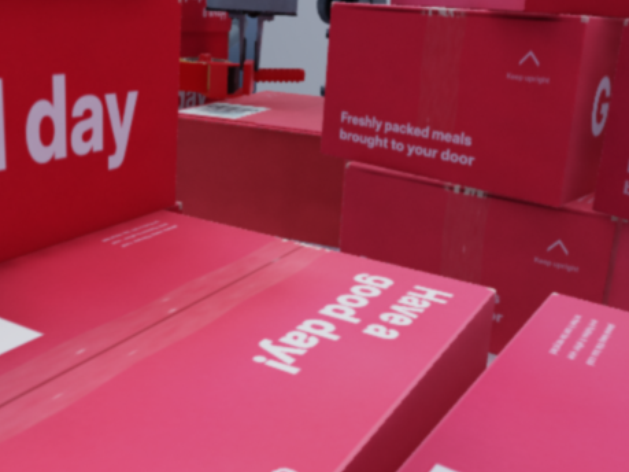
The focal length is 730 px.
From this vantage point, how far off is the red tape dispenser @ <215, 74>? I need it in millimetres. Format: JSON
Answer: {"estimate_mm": 1181}
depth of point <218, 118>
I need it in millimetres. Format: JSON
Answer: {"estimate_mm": 1165}
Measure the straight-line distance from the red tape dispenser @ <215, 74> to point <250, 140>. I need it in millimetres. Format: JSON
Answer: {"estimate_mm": 131}
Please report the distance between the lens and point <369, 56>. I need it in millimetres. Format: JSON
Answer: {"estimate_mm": 845}
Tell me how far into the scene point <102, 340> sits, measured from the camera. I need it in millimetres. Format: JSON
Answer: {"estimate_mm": 409}
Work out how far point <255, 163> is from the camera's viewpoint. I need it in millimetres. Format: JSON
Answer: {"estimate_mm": 1158}
